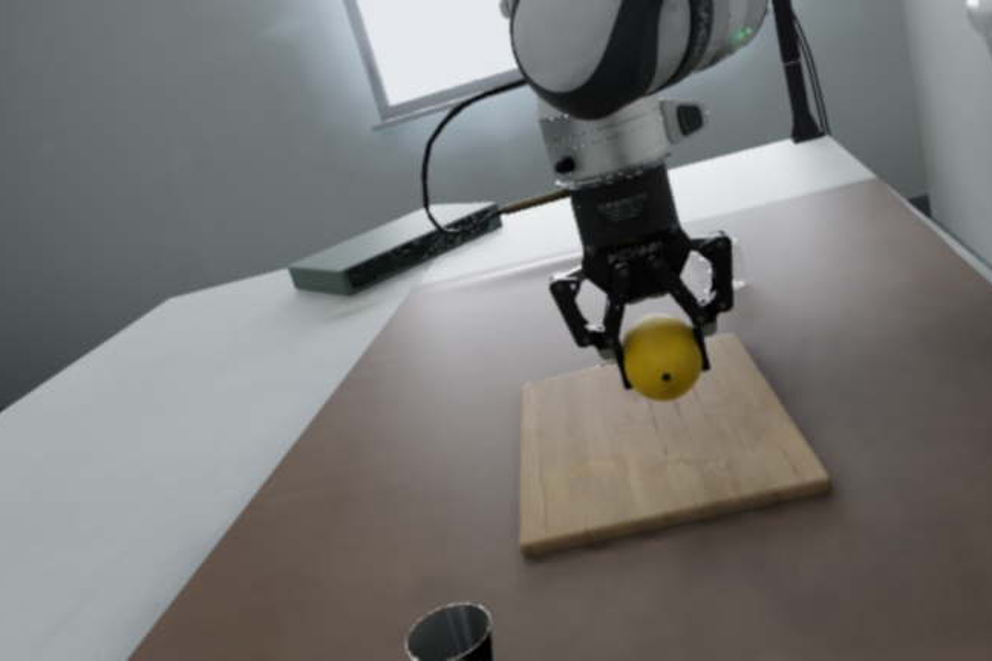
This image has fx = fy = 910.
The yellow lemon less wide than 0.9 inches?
no

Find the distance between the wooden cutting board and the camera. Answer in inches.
29.6 inches

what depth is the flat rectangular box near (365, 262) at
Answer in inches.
68.5 inches

